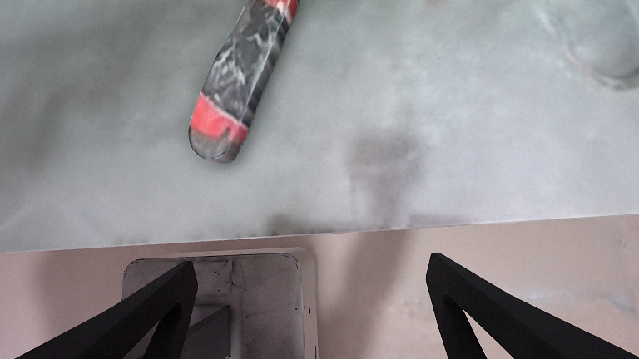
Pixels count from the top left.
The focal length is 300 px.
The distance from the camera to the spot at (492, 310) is 3 inches.
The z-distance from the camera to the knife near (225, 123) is 8 inches.
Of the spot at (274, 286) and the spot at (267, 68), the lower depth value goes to the spot at (267, 68).
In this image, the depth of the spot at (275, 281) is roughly 29 inches.
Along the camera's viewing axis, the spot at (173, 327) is 4 inches out.
